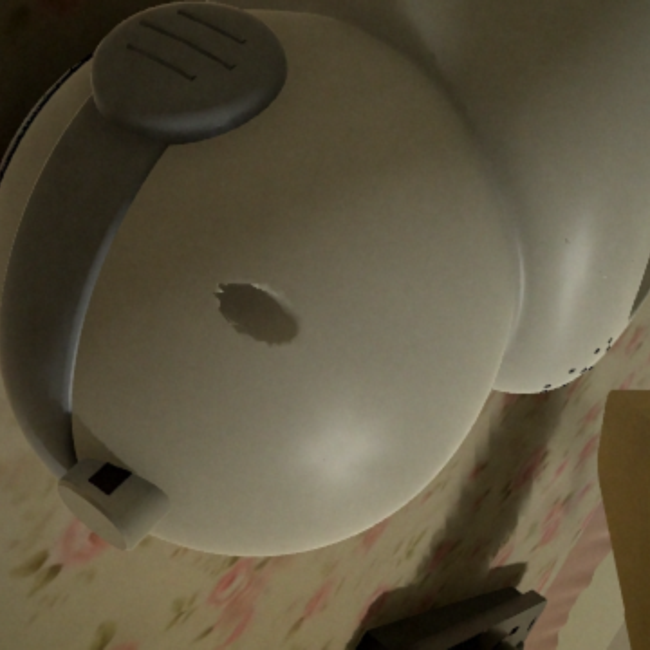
The gap between the jaw tips and the white rounded toy seen at <432, 199> is about 4.2 centimetres.
From the end effector fingertips to point <580, 255> it is 6.4 centimetres.
Relative to the gripper, point <396, 64> is on the right.
The along-axis distance from the fingertips to point <396, 64> works out to 4.5 centimetres.
